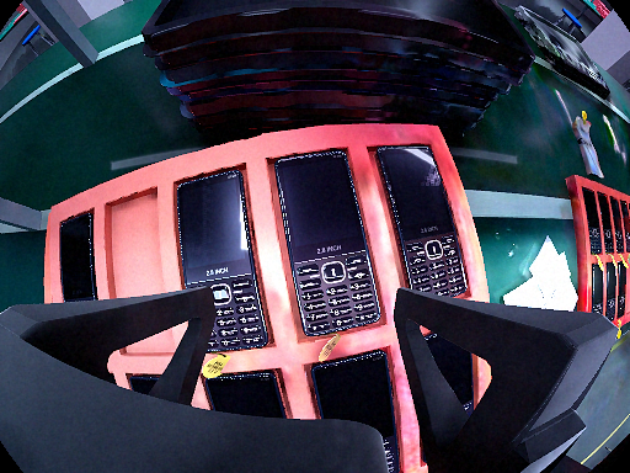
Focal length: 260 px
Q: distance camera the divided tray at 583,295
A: 27.8 centimetres
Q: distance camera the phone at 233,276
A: 16.7 centimetres
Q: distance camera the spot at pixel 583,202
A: 29.7 centimetres
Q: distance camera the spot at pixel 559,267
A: 28.9 centimetres
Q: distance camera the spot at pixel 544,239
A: 31.1 centimetres
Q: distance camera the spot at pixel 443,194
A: 19.2 centimetres
